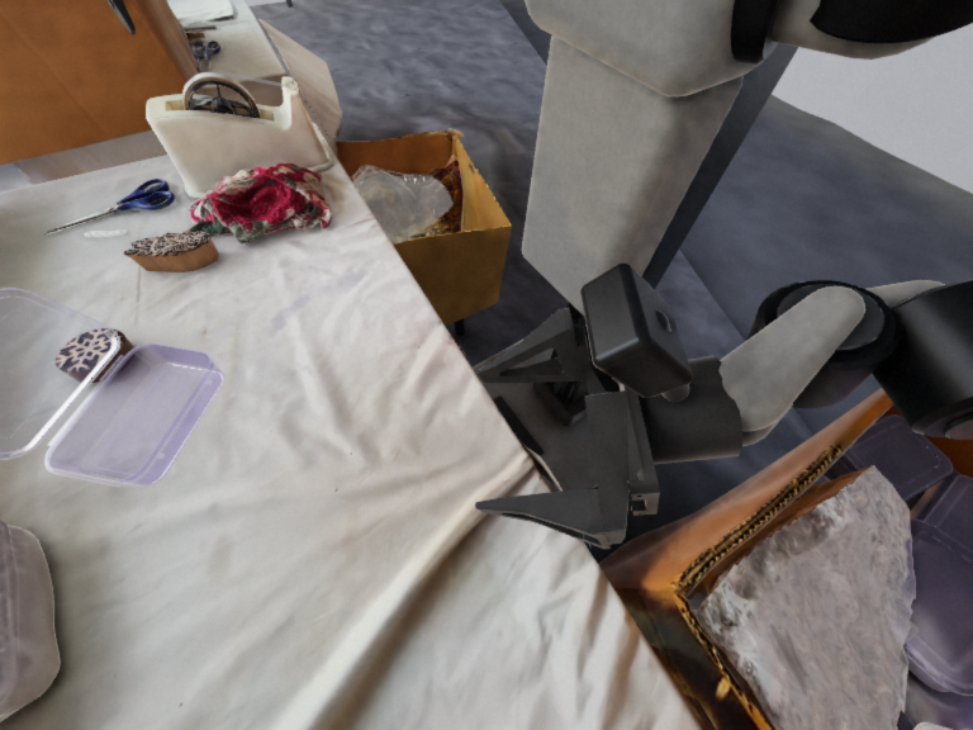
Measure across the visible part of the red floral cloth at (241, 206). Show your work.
True span ≈ 18.2 cm
Opposite edges: (190, 215), (322, 192)
Span in the image = sqrt((322 - 190)^2 + (215 - 192)^2) = 134 px
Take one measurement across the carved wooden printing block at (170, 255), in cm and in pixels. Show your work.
True span ≈ 5.0 cm
Opposite edges: (170, 233), (171, 272)
Span in the image = sqrt((171 - 170)^2 + (272 - 233)^2) = 39 px
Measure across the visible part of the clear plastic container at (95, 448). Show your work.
True span ≈ 10.4 cm
Opposite edges: (97, 385), (179, 453)
Span in the image = sqrt((179 - 97)^2 + (453 - 385)^2) = 107 px
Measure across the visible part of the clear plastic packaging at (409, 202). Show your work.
True span ≈ 15.6 cm
Opposite edges: (392, 175), (426, 227)
Span in the image = sqrt((426 - 392)^2 + (227 - 175)^2) = 62 px
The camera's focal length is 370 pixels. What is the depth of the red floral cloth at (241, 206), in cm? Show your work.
Distance = focal length * true span / span in the image = 370 * 18.2 / 134 = 50.3 cm
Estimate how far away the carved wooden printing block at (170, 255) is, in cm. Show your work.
Distance = focal length * true span / span in the image = 370 * 5.0 / 39 = 47.4 cm
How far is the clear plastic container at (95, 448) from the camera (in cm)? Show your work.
Distance = focal length * true span / span in the image = 370 * 10.4 / 107 = 36.0 cm
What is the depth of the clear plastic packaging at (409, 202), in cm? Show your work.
Distance = focal length * true span / span in the image = 370 * 15.6 / 62 = 93.1 cm
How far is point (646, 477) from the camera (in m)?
0.18
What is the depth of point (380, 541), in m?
0.33
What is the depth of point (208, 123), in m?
0.51
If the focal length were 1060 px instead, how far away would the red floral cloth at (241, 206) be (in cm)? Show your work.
Distance = focal length * true span / span in the image = 1060 * 18.2 / 134 = 144.0 cm
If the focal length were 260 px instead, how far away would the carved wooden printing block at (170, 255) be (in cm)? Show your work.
Distance = focal length * true span / span in the image = 260 * 5.0 / 39 = 33.3 cm
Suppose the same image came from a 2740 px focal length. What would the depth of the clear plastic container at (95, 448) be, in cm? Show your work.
Distance = focal length * true span / span in the image = 2740 * 10.4 / 107 = 266.3 cm
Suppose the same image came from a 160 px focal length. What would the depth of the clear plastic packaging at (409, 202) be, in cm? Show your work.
Distance = focal length * true span / span in the image = 160 * 15.6 / 62 = 40.3 cm
